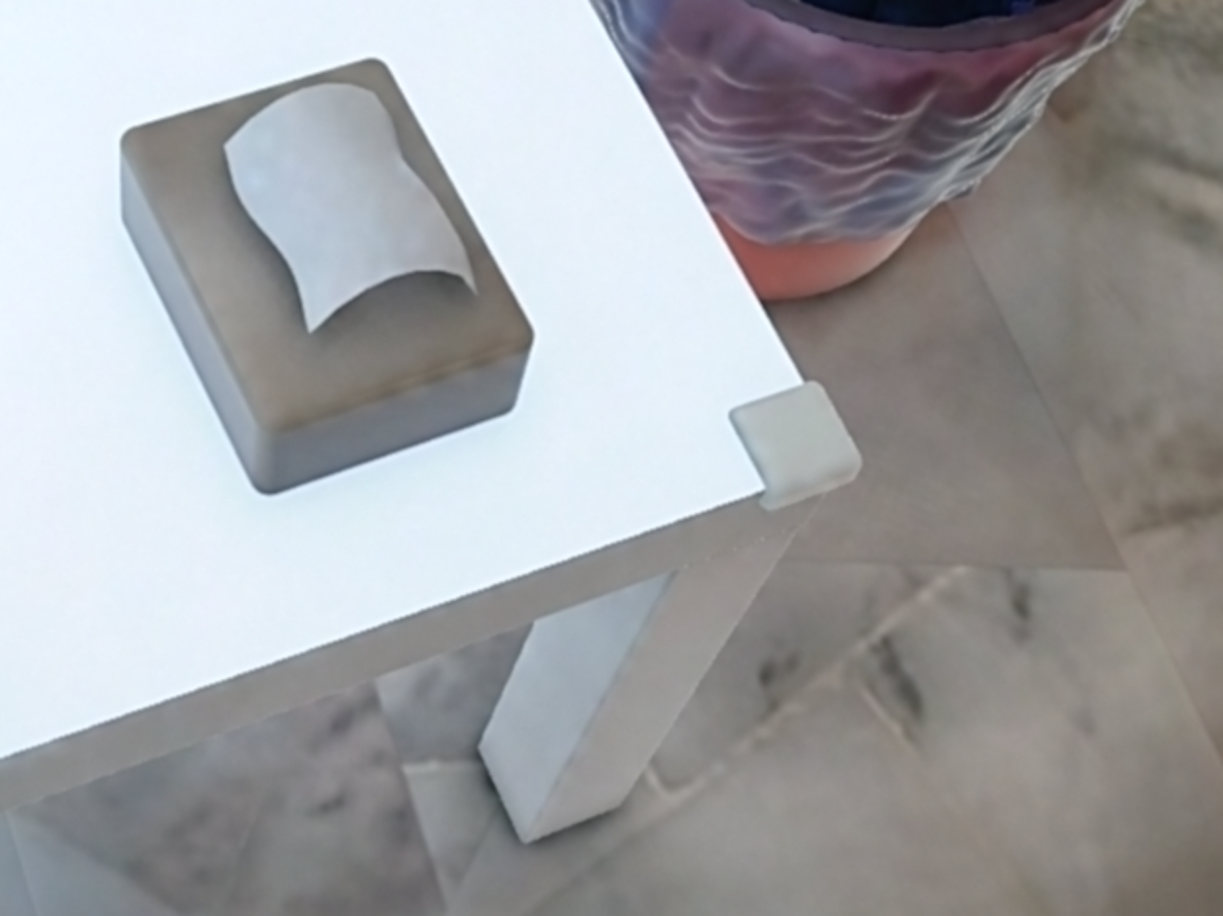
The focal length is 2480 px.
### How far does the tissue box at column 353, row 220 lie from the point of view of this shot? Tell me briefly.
69.2cm, roughly.

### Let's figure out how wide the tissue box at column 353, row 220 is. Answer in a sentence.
I'd put it at 9.4cm.

